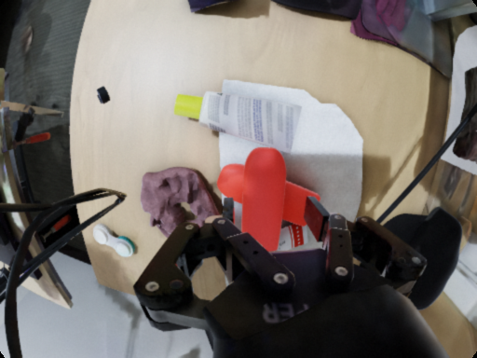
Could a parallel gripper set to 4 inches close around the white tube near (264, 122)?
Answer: Yes.
